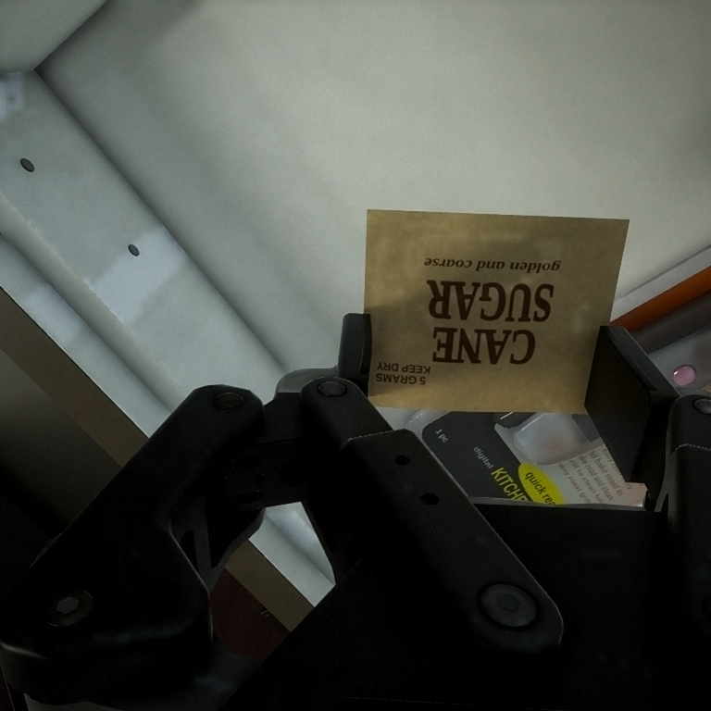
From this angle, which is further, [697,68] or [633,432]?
[697,68]

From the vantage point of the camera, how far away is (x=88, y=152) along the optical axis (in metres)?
0.300

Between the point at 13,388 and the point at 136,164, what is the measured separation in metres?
1.098

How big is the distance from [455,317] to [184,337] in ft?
0.554

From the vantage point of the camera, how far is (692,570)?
0.077 meters

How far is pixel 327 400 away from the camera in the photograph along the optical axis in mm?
117

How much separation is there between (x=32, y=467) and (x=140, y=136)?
122.4cm

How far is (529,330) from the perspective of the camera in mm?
157

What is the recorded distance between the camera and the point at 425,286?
0.154 meters

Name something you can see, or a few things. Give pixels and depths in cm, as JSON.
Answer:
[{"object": "brown sachet", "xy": [529, 284], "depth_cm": 15.3}]

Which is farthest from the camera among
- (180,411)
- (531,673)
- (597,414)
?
(597,414)

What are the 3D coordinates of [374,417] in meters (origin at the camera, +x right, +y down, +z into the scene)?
(0.003, 0.011, 0.112)

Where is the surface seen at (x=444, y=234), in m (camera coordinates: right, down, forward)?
(0.021, -0.028, 0.151)

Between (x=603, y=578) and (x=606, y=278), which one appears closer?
(x=603, y=578)

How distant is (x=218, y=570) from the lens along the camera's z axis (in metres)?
0.111

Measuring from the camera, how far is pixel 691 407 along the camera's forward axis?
120 mm

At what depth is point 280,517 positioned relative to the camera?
0.299 m

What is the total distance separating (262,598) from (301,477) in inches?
7.77
